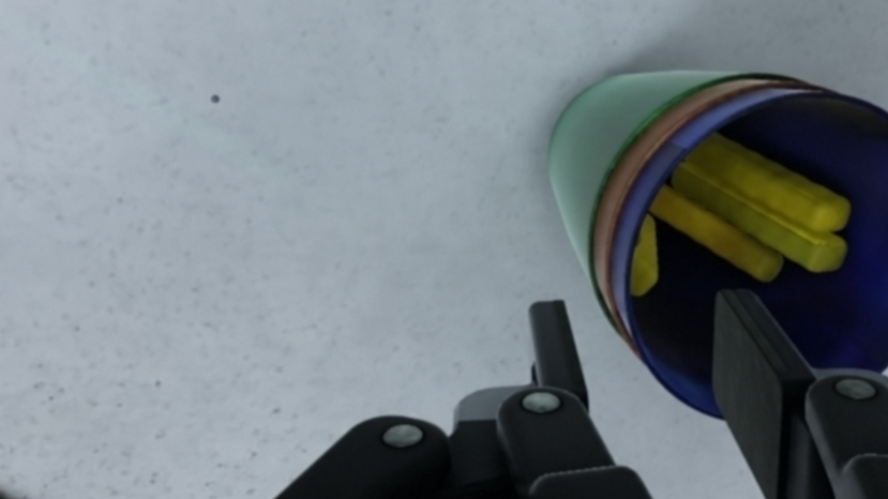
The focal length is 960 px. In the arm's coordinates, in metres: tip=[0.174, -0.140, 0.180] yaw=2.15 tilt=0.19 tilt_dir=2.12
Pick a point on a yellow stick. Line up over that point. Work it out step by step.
Yellow stick: pixel (725, 162)
Going straight down, the gripper lands at: (477, 158)
Gap right in the picture ≈ 0.060 m
Gap up in the picture ≈ 0.005 m
Picture right, in the arm's axes = (cos(yaw), sin(yaw)) = (cos(2.15), sin(2.15)) = (-0.547, 0.837)
Picture up, in the arm's axes = (-sin(yaw), cos(yaw)) = (-0.837, -0.547)
Move = gap right × picture right + gap up × picture up = 0.060 × (-0.547, 0.837) + 0.005 × (-0.837, -0.547) = (-0.037, 0.047) m
Target = tip + move = (0.174, -0.140) + (-0.037, 0.047) = (0.137, -0.093) m
Distance to move = √((-0.037)² + 0.047²) = 0.060 m
Lined up to begin with (within 0.02 m)? 0.060 ≥ 0.02, so no
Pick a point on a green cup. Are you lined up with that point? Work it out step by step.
Green cup: pixel (596, 124)
Going straight down, the gripper lands at: (477, 158)
Gap right in the picture ≈ 0.021 m
Gap up in the picture ≈ 0.020 m
Picture right, in the arm's axes = (cos(yaw), sin(yaw)) = (cos(2.15), sin(2.15)) = (-0.547, 0.837)
Picture up, in the arm's axes = (-sin(yaw), cos(yaw)) = (-0.837, -0.547)
Move = gap right × picture right + gap up × picture up = 0.021 × (-0.547, 0.837) + 0.020 × (-0.837, -0.547) = (-0.028, 0.007) m
Target = tip + move = (0.174, -0.140) + (-0.028, 0.007) = (0.146, -0.133) m
Distance to move = √((-0.028)² + 0.007²) = 0.029 m
Lined up (within 0.02 m)? 0.029 ≥ 0.02, so no
